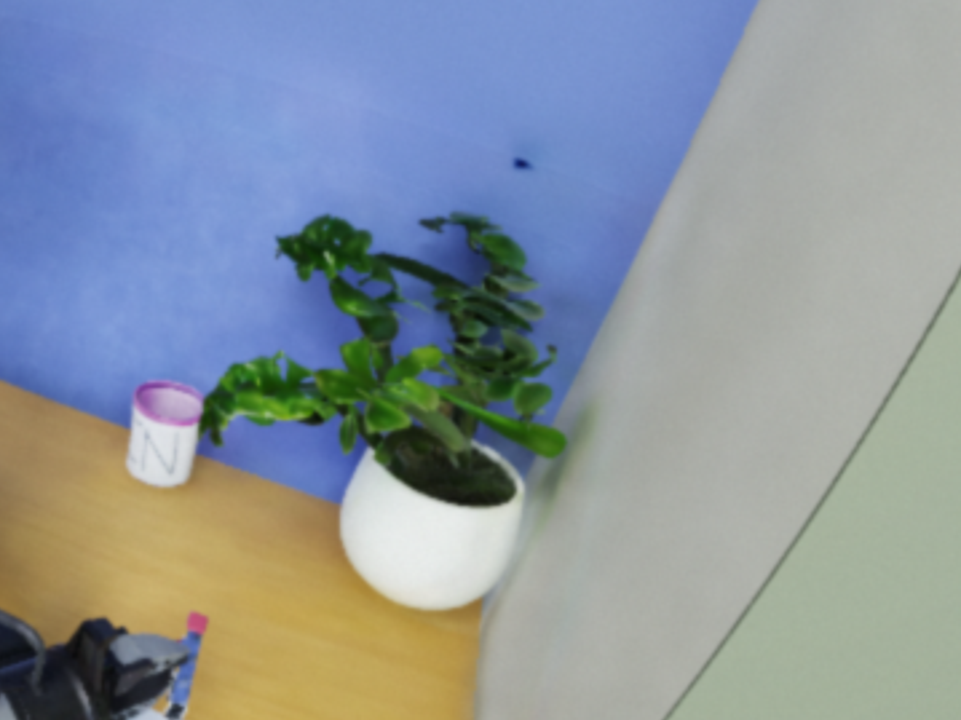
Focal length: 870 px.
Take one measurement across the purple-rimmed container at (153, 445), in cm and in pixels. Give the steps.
Physical size ≈ 12.9 cm
Opposite edges: (158, 487), (171, 380)
Size in the image = sqrt((171 - 158)^2 + (487 - 380)^2) = 108 px
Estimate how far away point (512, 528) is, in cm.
90.2
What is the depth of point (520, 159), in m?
0.89
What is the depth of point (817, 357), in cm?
43.2
